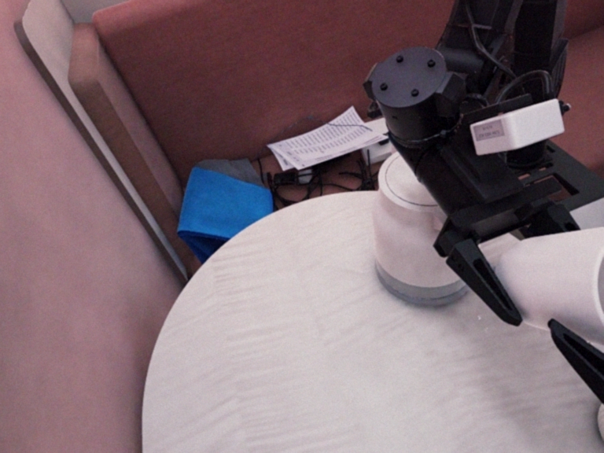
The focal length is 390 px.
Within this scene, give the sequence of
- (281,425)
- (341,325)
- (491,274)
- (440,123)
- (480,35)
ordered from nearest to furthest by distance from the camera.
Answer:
(491,274) < (440,123) < (480,35) < (281,425) < (341,325)

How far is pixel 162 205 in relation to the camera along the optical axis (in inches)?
39.41

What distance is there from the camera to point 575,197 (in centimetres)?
64.9

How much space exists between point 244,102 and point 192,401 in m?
0.92

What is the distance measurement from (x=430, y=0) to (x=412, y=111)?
1.12m

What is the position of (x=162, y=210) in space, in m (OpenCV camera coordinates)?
(-0.359, -0.041, 1.006)

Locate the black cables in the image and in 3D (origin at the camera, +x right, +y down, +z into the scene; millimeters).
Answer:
[366, 181], at (189, -134, 1156)

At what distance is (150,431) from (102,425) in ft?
0.23

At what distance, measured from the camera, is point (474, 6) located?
1.163 ft

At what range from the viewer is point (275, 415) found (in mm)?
493

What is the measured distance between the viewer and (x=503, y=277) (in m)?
0.29

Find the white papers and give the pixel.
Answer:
[315,143]

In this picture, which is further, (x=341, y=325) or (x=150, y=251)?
(x=150, y=251)

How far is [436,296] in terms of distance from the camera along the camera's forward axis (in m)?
0.53

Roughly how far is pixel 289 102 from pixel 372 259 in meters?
0.79

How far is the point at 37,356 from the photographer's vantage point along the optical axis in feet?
1.31

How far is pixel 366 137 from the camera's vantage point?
1.20m

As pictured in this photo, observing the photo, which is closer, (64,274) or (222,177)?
(64,274)

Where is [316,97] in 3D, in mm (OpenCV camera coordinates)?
(47, -422, 1277)
